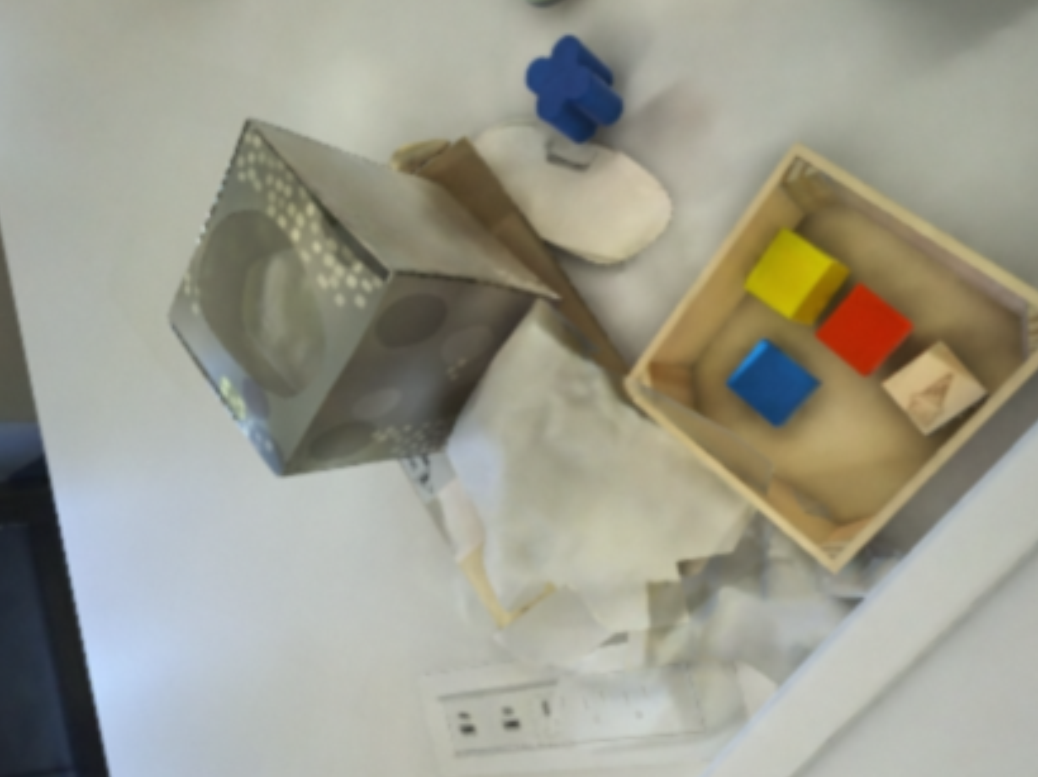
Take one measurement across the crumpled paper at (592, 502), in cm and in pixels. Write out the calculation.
Actual size: about 13.4 cm
Opposite edges: (461, 410), (676, 561)
Size in pixels = sqrt((676 - 461)^2 + (561 - 410)^2) = 263 px
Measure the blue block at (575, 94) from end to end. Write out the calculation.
Actual size: about 5.2 cm
Opposite edges: (539, 58), (607, 126)
Size in pixels = sqrt((607 - 539)^2 + (126 - 58)^2) = 96 px
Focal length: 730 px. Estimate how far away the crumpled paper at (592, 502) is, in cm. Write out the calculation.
Depth = focal length * actual size / size in pixels = 730 * 13.4 / 263 = 37.2 cm
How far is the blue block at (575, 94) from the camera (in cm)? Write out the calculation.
Depth = focal length * actual size / size in pixels = 730 * 5.2 / 96 = 39.5 cm
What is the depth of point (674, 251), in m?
0.406
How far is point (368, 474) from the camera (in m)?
0.543
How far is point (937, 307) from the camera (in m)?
0.338
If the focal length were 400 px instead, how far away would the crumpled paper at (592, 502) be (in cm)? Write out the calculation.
Depth = focal length * actual size / size in pixels = 400 * 13.4 / 263 = 20.4 cm
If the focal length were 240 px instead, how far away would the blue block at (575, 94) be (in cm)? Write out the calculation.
Depth = focal length * actual size / size in pixels = 240 * 5.2 / 96 = 13.0 cm
